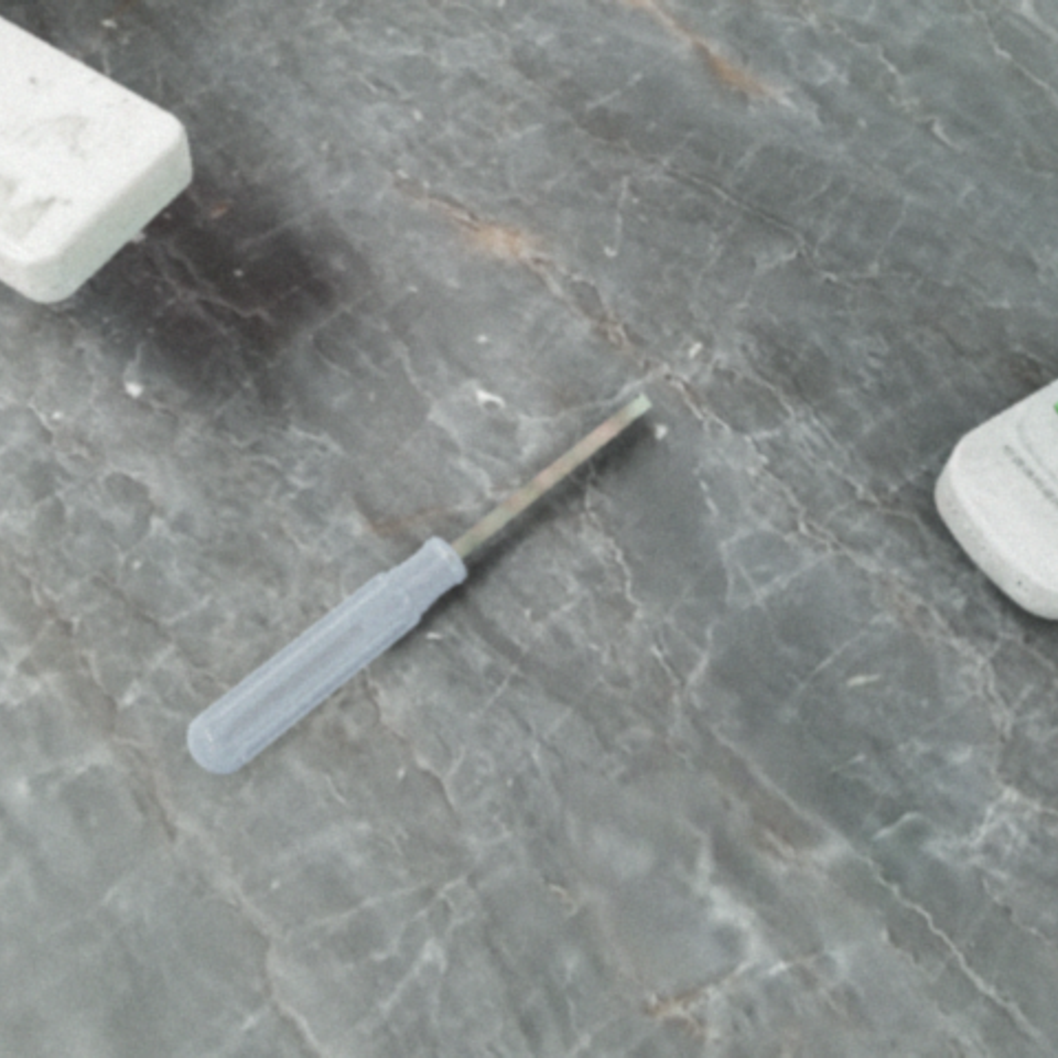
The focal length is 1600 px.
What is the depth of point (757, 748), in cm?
38.6
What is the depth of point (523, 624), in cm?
39.9
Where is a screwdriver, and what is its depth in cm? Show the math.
Pixel: (333, 649)
Opposite edges: (195, 760), (647, 398)
Size in pixels = sqrt((647 - 195)^2 + (760 - 398)^2) = 579 px
True size: about 14.9 cm
Depth = focal length * true size / size in pixels = 1600 * 14.9 / 579 = 41.2 cm
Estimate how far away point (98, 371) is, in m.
0.432
